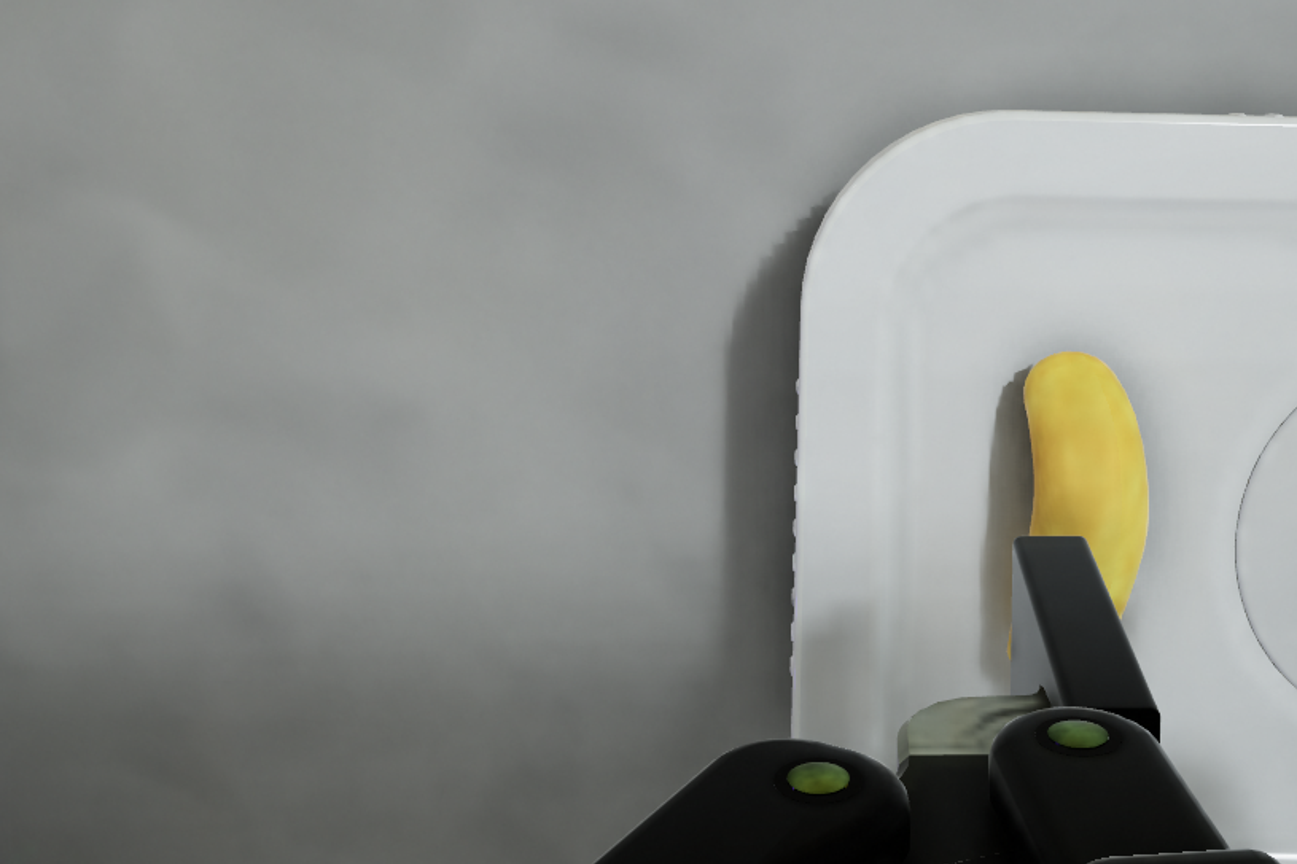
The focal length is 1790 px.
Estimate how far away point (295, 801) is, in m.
0.259
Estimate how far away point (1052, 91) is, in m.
0.247
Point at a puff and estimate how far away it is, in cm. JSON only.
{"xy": [1063, 419], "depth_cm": 20.5}
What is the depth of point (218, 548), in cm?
25.4
